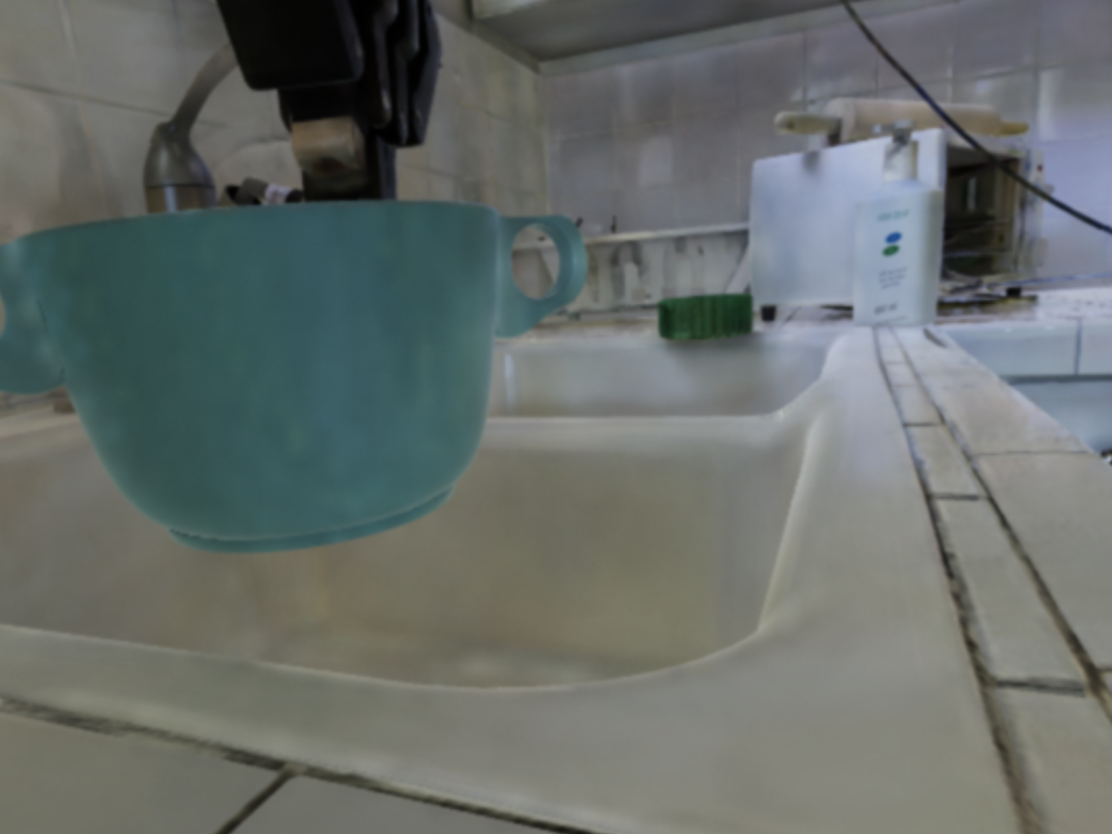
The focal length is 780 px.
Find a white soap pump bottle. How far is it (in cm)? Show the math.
Pixel: (908, 253)
Endpoints: (896, 326), (900, 180)
Span in the image = √((900 − 896)² + (326 − 180)²) = 146 px
Physical span ≈ 14.2 cm
Distance from the camera = focal length × physical span / span in the image = 780 × 14.2 / 146 = 75.9 cm
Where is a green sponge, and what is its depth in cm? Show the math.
Pixel: (684, 319)
Endpoints: (659, 316), (753, 316)
Span in the image = 753 − 659 = 94 px
Physical span ≈ 9.9 cm
Distance from the camera = focal length × physical span / span in the image = 780 × 9.9 / 94 = 82.1 cm
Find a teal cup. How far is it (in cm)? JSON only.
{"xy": [220, 350], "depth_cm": 13.0}
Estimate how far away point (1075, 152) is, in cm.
121.0
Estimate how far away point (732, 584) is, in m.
0.483
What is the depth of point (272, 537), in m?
0.152
